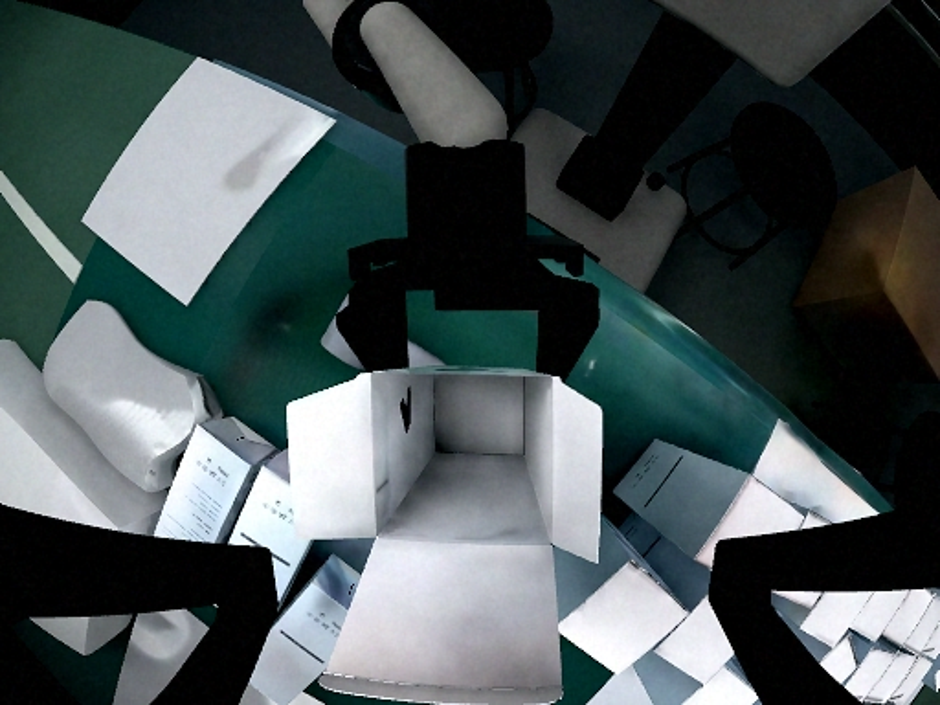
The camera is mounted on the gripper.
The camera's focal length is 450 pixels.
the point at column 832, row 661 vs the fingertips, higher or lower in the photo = lower
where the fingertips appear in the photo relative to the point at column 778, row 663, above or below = above
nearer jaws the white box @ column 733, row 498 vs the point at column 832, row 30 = the white box @ column 733, row 498
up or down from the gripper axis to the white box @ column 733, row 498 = down
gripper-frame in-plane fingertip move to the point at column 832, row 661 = 33.1 cm to the right and 23.4 cm down
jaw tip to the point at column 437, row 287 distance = 13.2 cm
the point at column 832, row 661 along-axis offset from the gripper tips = 17.7 cm
